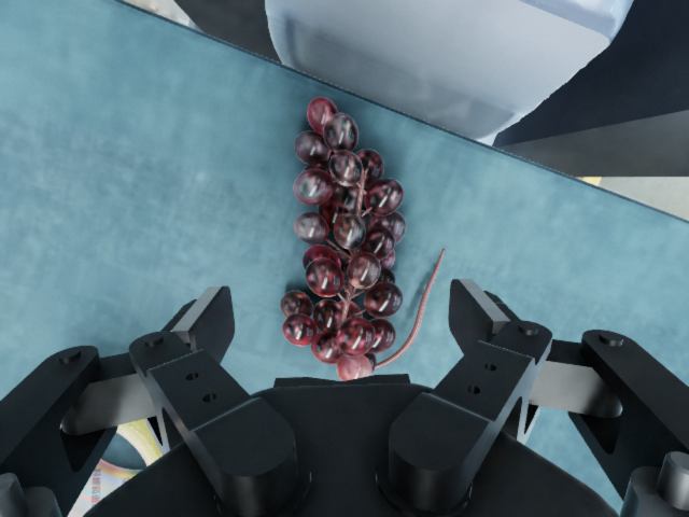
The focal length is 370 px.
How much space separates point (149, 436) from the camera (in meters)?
0.199

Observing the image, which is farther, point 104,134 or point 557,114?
point 557,114

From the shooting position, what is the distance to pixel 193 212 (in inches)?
8.80

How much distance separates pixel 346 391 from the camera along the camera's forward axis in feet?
0.265

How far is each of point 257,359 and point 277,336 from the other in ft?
0.067

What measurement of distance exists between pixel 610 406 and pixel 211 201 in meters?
0.207

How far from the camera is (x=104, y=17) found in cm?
20.1

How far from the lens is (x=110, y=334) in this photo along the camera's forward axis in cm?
23.9

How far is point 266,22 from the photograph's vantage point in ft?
1.406

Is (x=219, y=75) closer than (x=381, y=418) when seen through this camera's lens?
No

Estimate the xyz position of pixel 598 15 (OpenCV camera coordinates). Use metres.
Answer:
(0.169, -0.162, 0.251)

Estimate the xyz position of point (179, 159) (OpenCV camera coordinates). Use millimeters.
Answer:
(-96, -57, 217)

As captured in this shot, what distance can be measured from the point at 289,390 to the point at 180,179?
17.8 centimetres

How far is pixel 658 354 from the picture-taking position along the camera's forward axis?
0.811 feet

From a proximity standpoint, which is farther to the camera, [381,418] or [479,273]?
[479,273]

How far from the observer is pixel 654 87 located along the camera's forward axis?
1.051 feet

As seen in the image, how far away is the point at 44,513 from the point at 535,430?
0.909 ft
